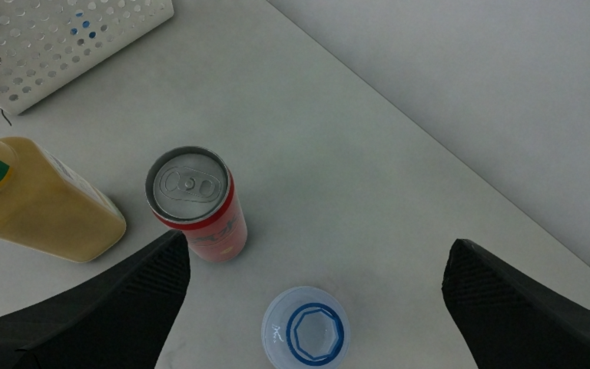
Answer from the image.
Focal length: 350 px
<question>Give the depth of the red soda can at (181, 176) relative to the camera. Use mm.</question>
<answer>The red soda can at (181, 176) has a depth from the camera of 229 mm.</answer>
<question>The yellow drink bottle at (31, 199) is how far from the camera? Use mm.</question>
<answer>From where the picture was taken, the yellow drink bottle at (31, 199) is about 230 mm away.</answer>
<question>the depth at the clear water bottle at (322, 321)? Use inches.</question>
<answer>Seen from the camera, the clear water bottle at (322, 321) lies at a depth of 7.8 in.</answer>
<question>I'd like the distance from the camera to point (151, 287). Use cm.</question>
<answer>From where the picture was taken, point (151, 287) is about 9.7 cm away.</answer>
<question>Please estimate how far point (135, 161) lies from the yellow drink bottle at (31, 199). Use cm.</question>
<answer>The Euclidean distance from point (135, 161) to the yellow drink bottle at (31, 199) measures 16.1 cm.</answer>
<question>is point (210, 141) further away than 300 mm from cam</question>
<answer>Yep</answer>
